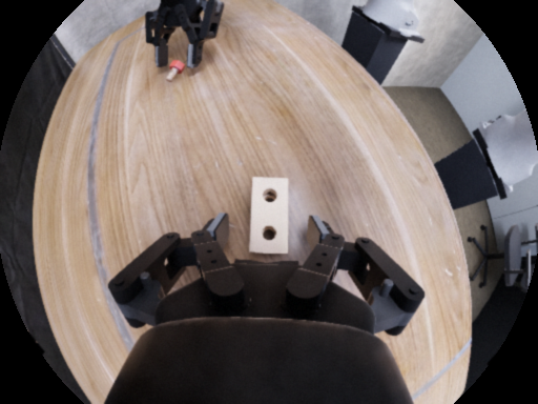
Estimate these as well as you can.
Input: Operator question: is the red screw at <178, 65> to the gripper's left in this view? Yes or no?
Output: Yes.
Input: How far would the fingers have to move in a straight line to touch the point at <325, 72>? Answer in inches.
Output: The gap from the gripper tips to the point at <325, 72> is around 9.6 inches.
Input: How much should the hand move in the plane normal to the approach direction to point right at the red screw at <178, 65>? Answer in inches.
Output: The in-plane displacement from the gripper axis to the red screw at <178, 65> amounts to 5.5 inches to the left and 7.9 inches up.
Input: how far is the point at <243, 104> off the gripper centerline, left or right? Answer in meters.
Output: To line the gripper up with the point at <243, 104>, it needs to move 0.032 meters to the left.
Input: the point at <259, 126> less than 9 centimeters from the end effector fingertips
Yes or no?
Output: No.
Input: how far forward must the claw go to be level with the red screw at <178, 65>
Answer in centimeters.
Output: The forward distance from the fingertips along the tool axis to the red screw at <178, 65> is 11.8 centimeters.
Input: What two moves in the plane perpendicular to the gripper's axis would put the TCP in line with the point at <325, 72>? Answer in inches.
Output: In gripper coordinates, pointing the fingers straight at the point at <325, 72> calls for a shift of 3.3 inches to the right and 7.2 inches up.
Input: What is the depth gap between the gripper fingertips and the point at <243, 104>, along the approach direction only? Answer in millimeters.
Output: Projected onto the approach axis, the distance from the fingertips to the point at <243, 104> comes to 93 millimeters.
